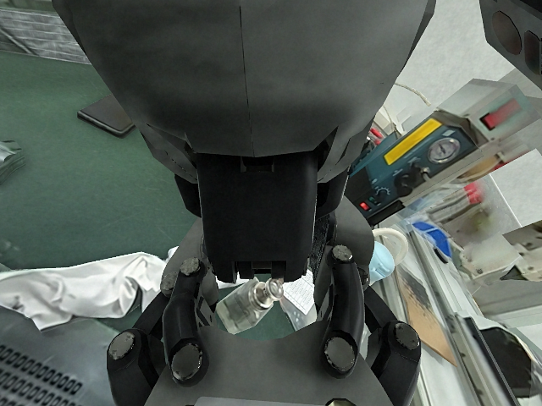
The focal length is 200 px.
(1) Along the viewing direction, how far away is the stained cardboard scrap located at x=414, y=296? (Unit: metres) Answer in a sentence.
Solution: In this image, the depth of the stained cardboard scrap is roughly 0.378 m.
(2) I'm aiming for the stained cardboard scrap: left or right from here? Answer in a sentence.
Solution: The stained cardboard scrap is positioned to the gripper's right.
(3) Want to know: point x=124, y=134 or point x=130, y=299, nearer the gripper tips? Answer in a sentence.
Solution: The fingertips lie closer to one of point x=124, y=134 and point x=130, y=299: point x=130, y=299.
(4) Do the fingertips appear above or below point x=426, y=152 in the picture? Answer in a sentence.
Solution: In the picture, the fingertips are below point x=426, y=152.
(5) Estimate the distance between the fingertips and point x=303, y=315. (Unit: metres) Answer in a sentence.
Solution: The separation between the fingertips and point x=303, y=315 measures 0.281 m.
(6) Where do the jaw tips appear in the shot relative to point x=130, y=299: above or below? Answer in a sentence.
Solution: The jaw tips appear above point x=130, y=299 in the shot.
